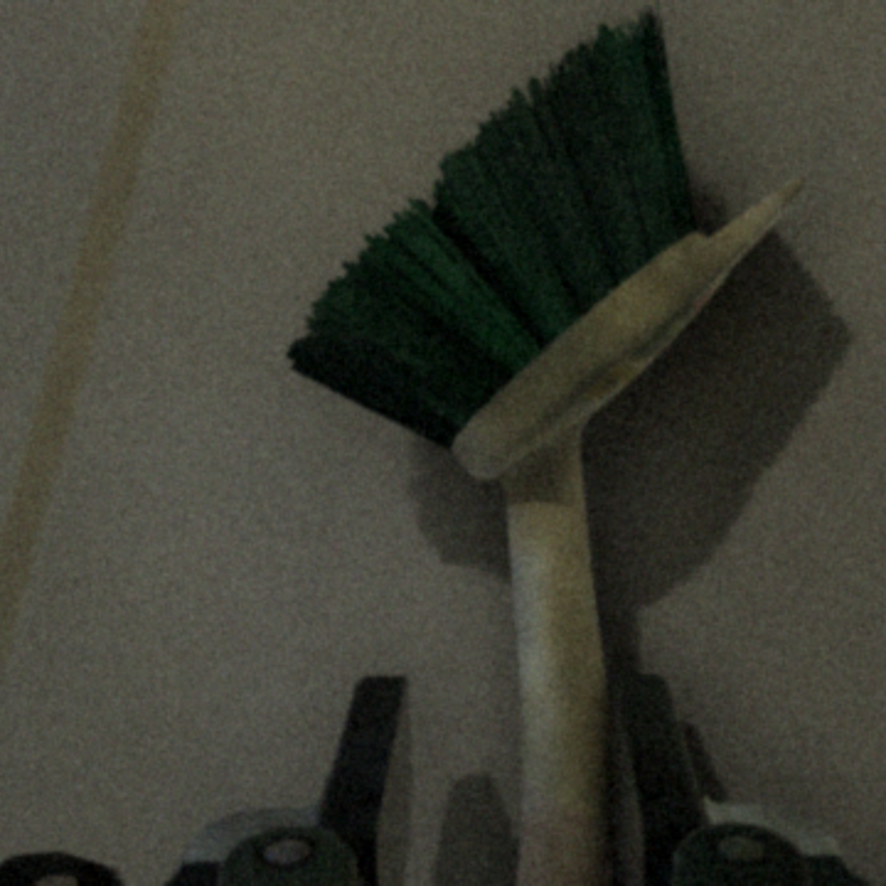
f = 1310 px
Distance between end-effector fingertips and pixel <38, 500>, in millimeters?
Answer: 105 millimeters.
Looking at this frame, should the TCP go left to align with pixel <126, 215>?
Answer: Yes.
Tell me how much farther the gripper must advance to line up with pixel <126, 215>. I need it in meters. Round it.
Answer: 0.08 meters.
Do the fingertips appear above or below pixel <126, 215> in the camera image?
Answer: Below.
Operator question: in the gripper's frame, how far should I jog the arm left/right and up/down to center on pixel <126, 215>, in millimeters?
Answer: Left 67 millimeters, up 60 millimeters.
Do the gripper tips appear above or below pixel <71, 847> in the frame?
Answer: Above.
